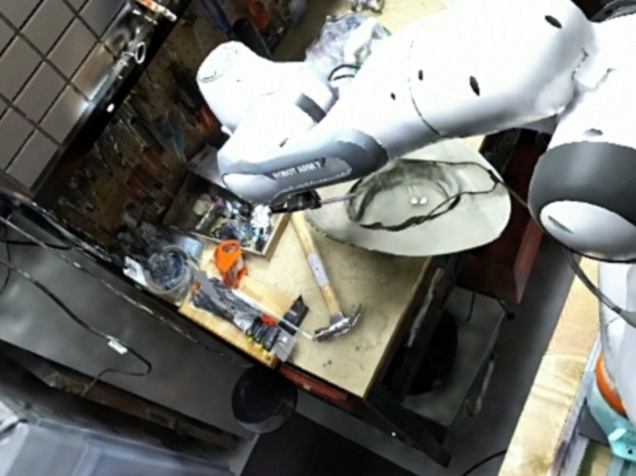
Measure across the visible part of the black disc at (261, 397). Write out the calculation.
Physical size: about 15.4 cm
Edges: (242, 374), (285, 425)
Apparent size = sqrt((285 - 242)^2 + (425 - 374)^2) = 67 px
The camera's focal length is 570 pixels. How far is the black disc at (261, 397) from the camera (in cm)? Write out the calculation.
Distance from the camera = focal length * physical size / apparent size = 570 * 15.4 / 67 = 131.0 cm
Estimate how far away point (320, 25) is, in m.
1.511
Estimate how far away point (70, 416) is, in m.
1.531
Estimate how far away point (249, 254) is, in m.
1.241
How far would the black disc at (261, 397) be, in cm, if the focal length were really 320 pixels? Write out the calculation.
Distance from the camera = focal length * physical size / apparent size = 320 * 15.4 / 67 = 73.6 cm
